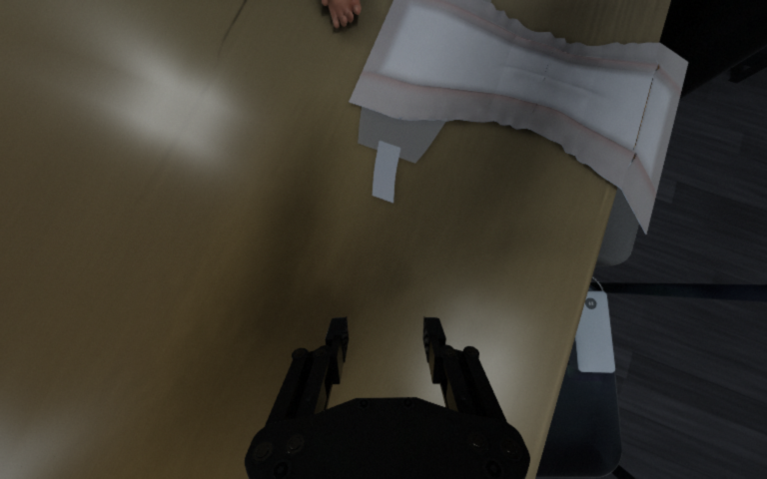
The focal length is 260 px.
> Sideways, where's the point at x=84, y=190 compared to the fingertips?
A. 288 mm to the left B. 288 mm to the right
A.
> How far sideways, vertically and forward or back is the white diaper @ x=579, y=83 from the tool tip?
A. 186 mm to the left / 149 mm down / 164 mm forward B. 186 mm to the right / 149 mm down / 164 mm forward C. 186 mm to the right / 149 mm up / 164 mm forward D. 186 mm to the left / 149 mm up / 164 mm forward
C.
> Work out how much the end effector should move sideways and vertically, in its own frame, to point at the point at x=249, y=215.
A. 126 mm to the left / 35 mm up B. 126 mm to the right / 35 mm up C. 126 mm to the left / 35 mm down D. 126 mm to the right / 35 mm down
A.
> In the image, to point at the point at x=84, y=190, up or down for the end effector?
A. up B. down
A.
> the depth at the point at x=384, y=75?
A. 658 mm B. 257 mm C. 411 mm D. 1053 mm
B.
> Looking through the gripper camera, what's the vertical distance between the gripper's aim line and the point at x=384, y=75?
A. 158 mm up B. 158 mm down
A.
